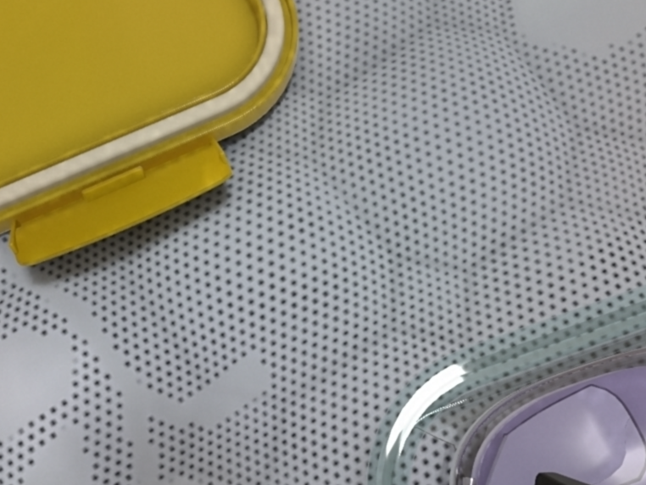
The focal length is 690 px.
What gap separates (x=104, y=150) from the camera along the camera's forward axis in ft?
0.646

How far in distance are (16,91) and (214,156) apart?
0.224 ft

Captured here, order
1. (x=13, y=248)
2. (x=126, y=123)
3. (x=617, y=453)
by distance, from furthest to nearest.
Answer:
(x=126, y=123), (x=13, y=248), (x=617, y=453)

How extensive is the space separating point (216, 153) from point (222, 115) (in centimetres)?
1.6

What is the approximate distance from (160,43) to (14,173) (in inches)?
2.33

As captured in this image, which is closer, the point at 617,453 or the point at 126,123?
the point at 617,453

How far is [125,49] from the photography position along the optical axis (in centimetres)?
21.3

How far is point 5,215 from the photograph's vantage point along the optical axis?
0.192 meters

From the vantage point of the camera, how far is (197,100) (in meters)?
0.202

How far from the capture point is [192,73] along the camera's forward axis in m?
0.212

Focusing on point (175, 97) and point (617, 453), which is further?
point (175, 97)

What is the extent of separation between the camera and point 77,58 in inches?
8.34

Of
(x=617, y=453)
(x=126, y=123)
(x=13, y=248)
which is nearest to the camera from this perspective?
(x=617, y=453)

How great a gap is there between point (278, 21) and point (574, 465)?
0.145 meters

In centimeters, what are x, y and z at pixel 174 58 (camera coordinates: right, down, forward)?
(-4.6, -5.6, 21.3)

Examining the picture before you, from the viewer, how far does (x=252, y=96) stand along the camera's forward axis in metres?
0.206

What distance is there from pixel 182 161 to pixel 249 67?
3.5 centimetres

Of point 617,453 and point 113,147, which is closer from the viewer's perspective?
point 617,453

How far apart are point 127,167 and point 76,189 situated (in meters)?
0.016

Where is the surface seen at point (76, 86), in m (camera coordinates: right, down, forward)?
(-0.075, -0.048, 0.209)

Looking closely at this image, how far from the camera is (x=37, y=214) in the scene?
19.8cm

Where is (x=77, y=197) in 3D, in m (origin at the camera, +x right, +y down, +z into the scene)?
(-0.072, -0.013, 0.200)

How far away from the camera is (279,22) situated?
0.689ft
